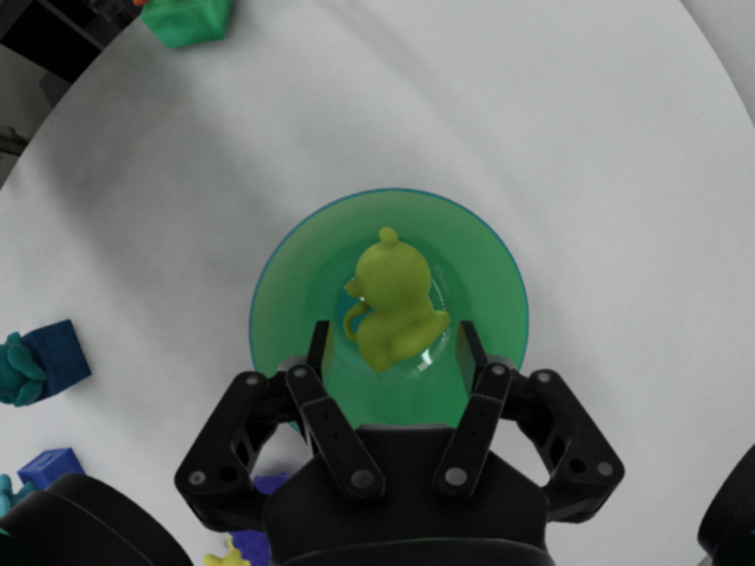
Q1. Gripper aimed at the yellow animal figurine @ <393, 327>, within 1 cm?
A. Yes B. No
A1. B.

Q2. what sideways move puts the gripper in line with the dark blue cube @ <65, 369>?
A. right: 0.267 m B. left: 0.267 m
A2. B.

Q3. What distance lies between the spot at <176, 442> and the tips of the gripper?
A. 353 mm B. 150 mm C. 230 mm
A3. C.

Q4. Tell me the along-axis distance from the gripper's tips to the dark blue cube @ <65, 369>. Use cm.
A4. 0.8 cm

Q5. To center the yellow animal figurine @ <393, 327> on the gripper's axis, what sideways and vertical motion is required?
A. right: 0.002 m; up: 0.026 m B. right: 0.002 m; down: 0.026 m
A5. B.

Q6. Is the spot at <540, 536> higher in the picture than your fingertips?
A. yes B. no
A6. B.

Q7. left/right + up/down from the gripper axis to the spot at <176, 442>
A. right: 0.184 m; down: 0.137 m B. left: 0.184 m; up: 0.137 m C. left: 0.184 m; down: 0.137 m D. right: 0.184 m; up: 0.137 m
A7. C.

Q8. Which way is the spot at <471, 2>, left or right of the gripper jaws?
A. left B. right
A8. B.

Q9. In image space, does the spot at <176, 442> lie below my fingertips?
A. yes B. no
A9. A.

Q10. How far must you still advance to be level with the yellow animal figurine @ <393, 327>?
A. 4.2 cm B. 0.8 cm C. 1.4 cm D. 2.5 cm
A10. A.

